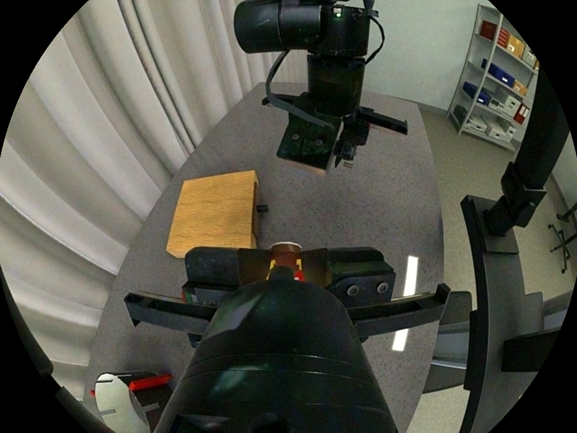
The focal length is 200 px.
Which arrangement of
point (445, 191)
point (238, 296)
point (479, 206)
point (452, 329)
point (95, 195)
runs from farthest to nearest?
point (445, 191) > point (452, 329) > point (95, 195) > point (479, 206) > point (238, 296)

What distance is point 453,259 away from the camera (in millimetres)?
1062

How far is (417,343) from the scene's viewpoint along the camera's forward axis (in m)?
0.27

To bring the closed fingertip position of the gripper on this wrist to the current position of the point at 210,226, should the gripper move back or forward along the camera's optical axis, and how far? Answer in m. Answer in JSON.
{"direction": "forward", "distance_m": 0.208}

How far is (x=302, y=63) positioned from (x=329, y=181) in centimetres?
153.9

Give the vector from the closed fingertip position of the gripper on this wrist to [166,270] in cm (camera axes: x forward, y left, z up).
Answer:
(21.5, 26.9, -8.7)

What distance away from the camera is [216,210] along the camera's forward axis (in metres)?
0.40

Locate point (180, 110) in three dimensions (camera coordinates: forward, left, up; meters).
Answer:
(0.506, 0.335, 0.326)

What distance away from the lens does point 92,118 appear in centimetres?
25.2

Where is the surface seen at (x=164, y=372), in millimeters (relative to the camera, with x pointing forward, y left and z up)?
(267, 250, -314)

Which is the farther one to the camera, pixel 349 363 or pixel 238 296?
pixel 238 296

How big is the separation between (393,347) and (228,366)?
370mm

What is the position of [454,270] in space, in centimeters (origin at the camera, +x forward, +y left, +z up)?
(102.2, -112.9, -37.0)

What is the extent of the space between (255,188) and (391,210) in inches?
11.92

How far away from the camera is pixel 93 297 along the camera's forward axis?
0.32 m

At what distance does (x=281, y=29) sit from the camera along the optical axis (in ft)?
0.38

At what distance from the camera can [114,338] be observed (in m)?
0.30

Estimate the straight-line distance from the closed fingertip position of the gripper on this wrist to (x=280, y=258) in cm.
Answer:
0.6

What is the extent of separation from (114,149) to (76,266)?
1.004ft

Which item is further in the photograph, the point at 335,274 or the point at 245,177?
the point at 245,177

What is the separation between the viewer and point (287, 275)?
6.8 cm

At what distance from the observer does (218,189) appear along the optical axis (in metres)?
0.42

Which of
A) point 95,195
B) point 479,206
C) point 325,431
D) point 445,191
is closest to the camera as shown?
point 325,431

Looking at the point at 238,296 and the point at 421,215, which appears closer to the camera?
the point at 238,296

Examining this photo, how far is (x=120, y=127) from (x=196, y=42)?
15.20 inches

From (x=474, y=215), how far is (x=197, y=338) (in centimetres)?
47.6

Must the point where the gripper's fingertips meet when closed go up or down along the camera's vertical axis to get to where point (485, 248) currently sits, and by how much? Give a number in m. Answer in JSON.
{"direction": "down", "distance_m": 0.025}
